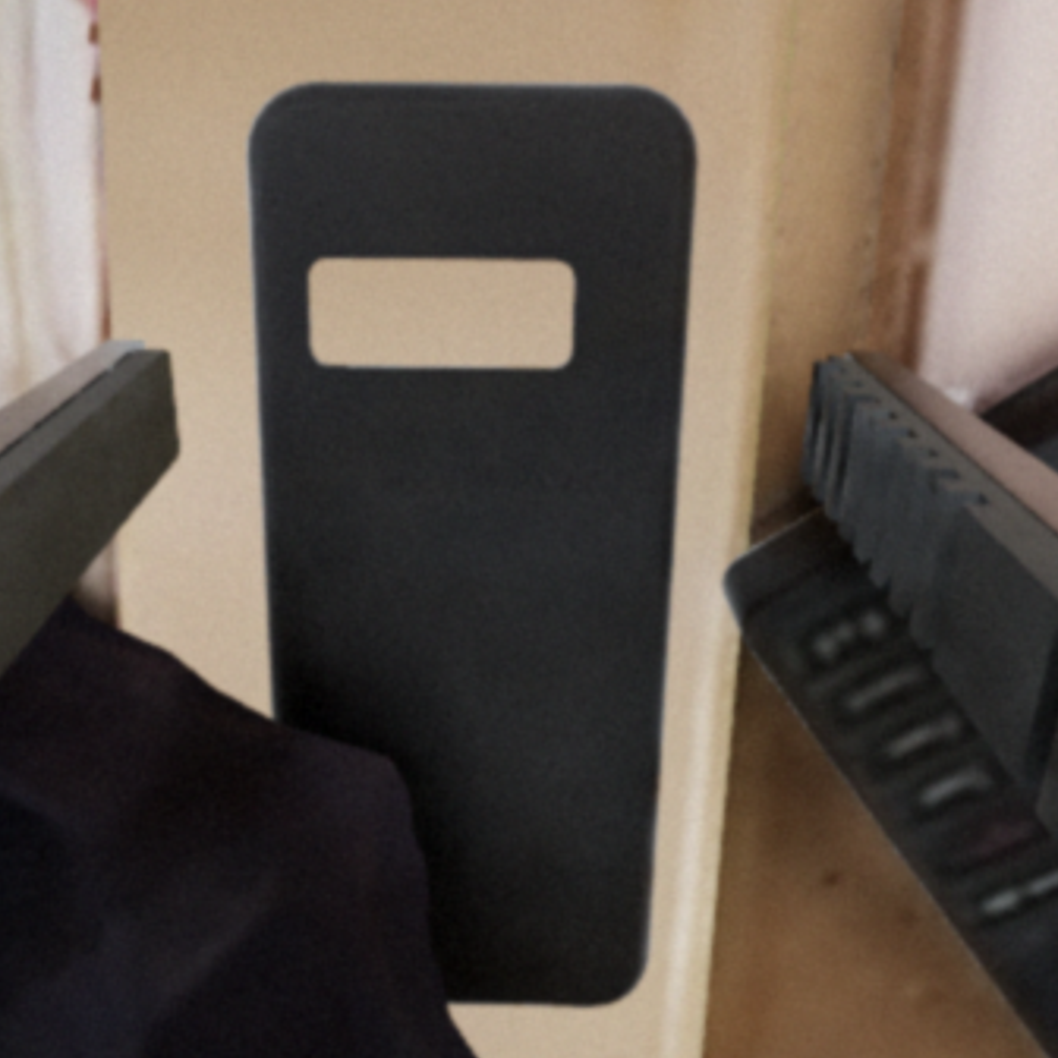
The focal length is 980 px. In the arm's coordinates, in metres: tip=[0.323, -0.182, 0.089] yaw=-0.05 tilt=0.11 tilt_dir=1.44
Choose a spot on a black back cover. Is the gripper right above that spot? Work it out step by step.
Black back cover: at (495, 562)
Going straight down, the gripper lands at: (490, 390)
Gap right in the picture ≈ 0.001 m
Gap up in the picture ≈ -0.020 m
Picture right, in the arm's axes = (cos(yaw), sin(yaw)) = (cos(-0.05), sin(-0.05)) = (0.999, -0.050)
Picture up, in the arm's axes = (-sin(yaw), cos(yaw)) = (0.050, 0.999)
Move = gap right · picture right + gap up · picture up = 0.001 · (0.999, -0.050) + (-0.020) · (0.050, 0.999) = (0.000, -0.020) m
New position = tip + move = (0.323, -0.182) + (0.000, -0.020) = (0.323, -0.202) m
Length of the move = √(0.000² + (-0.020)²) = 0.02000 m
Lined up (within 0.02 m)? 0.02000 ≥ 0.02, so no
